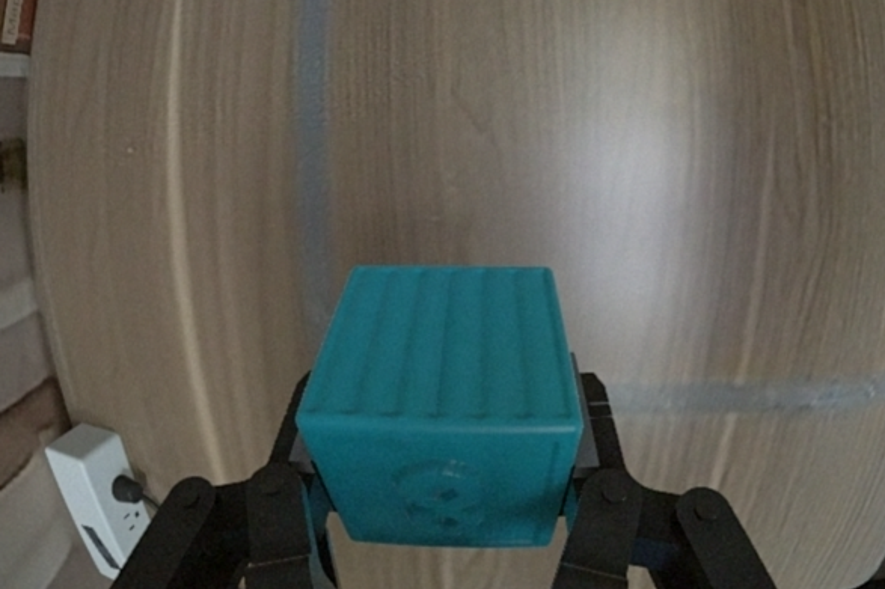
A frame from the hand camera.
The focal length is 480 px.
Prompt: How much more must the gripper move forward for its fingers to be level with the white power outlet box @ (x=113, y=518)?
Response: 1.2 inches.

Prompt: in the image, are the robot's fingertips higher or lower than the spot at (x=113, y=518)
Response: Higher.

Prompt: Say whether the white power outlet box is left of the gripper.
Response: Yes.

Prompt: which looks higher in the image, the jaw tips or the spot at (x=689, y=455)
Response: The jaw tips.

